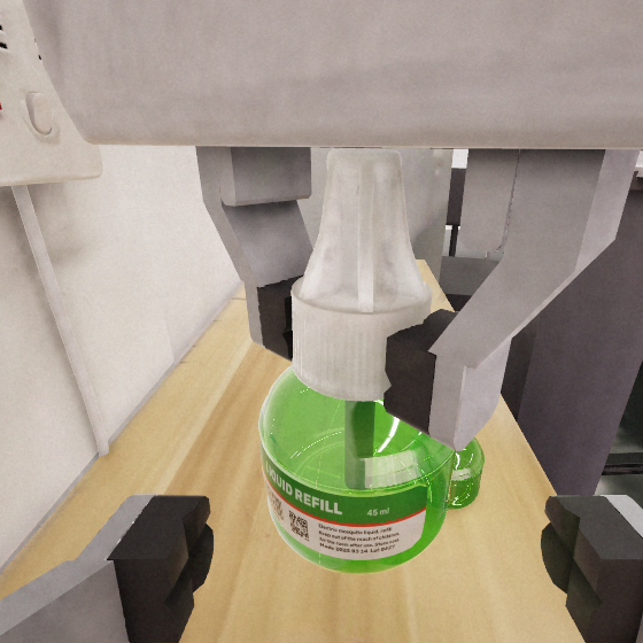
The lateral correction needed for the power strip cable is to the left.
With respect to the fingers, the spot at (153, 473) is located on the left.
For the tool tip to get to the spot at (97, 154), move it 6.2 inches left, 3.9 inches up and 6.8 inches forward.
The spot at (152, 390) lies to the gripper's left.
Relative to the camera, the power strip cable sits at a depth of 7.7 inches.
Along where the gripper points, the separation between its tips and the spot at (153, 473) is 5.9 inches.
In the pointing direction, the distance still to close between the jaws and the spot at (152, 390) is 9.6 inches.
